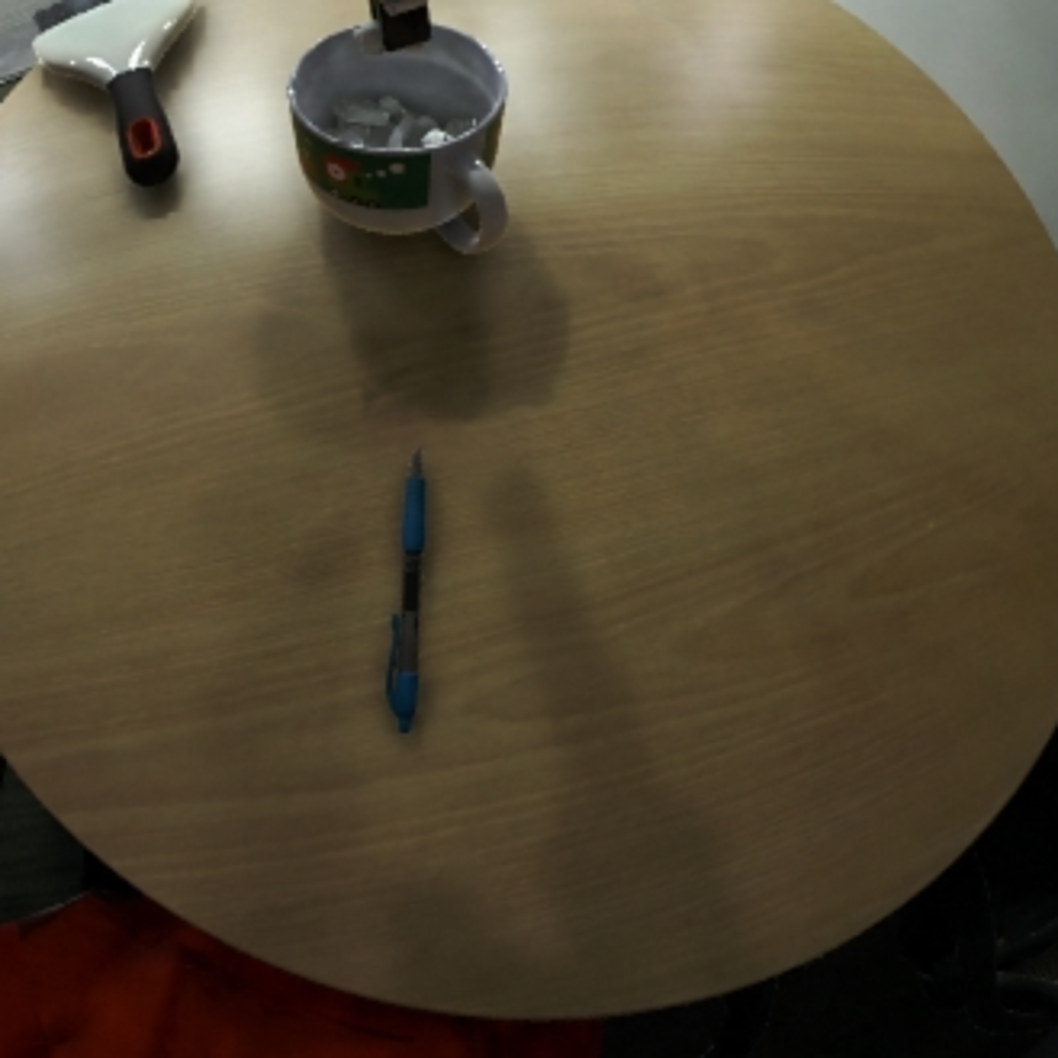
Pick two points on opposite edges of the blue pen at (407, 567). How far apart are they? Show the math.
Actual size ≈ 13.8 cm
Opposite edges: (400, 733), (412, 450)
Size in pixels = sqrt((412 - 400)^2 + (733 - 450)^2) = 283 px
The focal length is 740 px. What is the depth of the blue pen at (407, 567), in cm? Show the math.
Depth = focal length * actual size / size in pixels = 740 * 13.8 / 283 = 36.1 cm
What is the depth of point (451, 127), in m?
0.427
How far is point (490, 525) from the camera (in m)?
0.370
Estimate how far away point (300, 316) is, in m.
0.407
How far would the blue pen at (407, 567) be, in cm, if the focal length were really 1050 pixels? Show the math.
Depth = focal length * actual size / size in pixels = 1050 * 13.8 / 283 = 51.2 cm
